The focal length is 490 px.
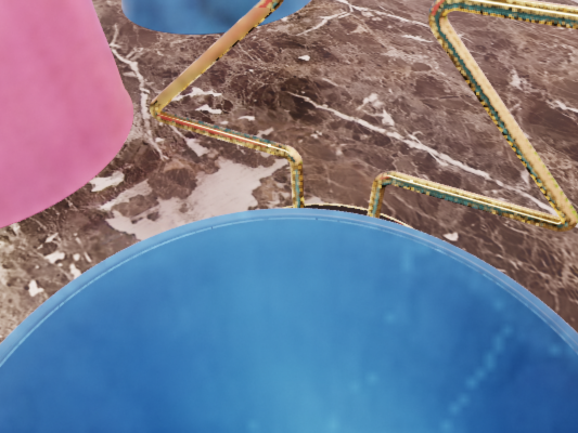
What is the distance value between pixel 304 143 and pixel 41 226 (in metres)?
0.19

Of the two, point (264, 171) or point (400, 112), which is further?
point (400, 112)

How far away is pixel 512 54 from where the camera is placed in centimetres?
44.1

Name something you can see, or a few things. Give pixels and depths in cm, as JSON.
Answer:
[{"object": "gold wine glass rack", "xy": [562, 12], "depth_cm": 10.9}]

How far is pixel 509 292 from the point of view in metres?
0.07

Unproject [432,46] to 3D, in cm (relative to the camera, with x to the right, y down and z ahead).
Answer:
(13.2, -15.8, 45.5)

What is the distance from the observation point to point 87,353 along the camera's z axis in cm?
7.6

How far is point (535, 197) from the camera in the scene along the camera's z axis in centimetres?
31.9

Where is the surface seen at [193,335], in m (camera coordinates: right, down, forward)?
(-0.018, 0.023, 0.093)

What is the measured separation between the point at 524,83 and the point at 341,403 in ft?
1.24

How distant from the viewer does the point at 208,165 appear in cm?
34.9

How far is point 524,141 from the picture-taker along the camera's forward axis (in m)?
0.13

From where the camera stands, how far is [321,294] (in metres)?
0.09

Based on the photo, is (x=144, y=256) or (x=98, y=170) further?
(x=98, y=170)

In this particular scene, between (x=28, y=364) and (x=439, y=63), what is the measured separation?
434mm

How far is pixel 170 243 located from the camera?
7.6 cm

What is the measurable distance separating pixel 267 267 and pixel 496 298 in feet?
0.12

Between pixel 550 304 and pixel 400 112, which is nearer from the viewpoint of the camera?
pixel 550 304
